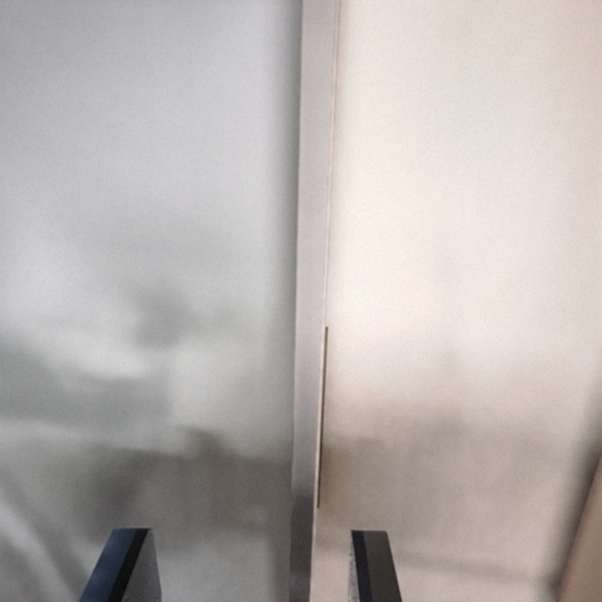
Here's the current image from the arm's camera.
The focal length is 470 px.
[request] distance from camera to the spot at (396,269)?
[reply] 12.0 cm
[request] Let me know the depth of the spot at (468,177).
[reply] 11.1 cm
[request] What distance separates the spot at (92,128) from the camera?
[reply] 11.1 cm
